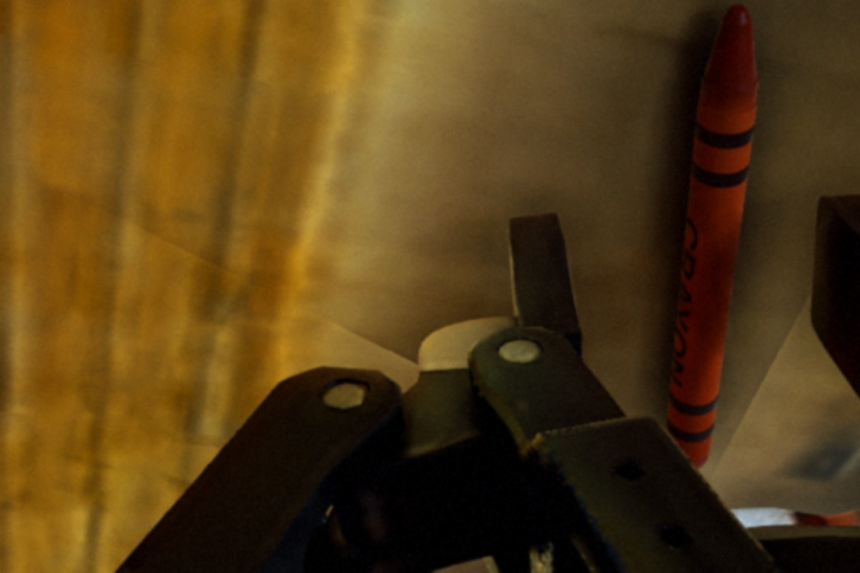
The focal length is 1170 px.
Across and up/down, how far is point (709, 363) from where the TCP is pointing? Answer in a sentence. To point right at point (709, 363), I need to shift 0.6 cm to the right and 2.1 cm down.
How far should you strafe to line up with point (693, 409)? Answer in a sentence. Measured left/right from the fingertips, point (693, 409) sits 0.5 cm to the right.
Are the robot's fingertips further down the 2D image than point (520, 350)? No.
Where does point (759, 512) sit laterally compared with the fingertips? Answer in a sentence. Seen from the wrist camera, point (759, 512) is offset from the fingertips by 2.2 cm to the right.
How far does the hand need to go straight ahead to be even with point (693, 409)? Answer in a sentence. Only counting the approach direction, point (693, 409) is forward of the fingertip plane by 0.8 cm.
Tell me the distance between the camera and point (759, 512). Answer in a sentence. The camera is separated from point (759, 512) by 21.8 cm.
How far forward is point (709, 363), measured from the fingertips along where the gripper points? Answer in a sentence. To be level with point (709, 363), the gripper must still advance 0.6 cm.
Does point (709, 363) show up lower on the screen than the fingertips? Yes.
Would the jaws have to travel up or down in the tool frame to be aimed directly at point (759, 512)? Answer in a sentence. To aim directly at point (759, 512), the end effector must shift, in its own frame, down.
